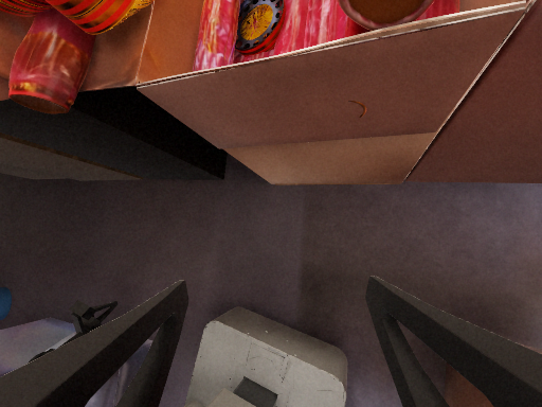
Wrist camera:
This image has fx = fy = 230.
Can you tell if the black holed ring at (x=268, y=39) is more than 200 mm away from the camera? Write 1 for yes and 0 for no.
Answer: 1
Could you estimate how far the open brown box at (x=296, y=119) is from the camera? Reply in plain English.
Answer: It's roughly 452 mm from the lens.
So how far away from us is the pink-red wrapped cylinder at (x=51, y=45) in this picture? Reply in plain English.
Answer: 413 mm from the camera.
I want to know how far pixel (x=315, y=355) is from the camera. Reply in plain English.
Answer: That's 736 mm.
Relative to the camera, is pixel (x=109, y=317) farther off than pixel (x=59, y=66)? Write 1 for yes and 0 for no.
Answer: 1
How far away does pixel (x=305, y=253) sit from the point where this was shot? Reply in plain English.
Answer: It's 985 mm away.
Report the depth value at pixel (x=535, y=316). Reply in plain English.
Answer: About 712 mm from the camera.
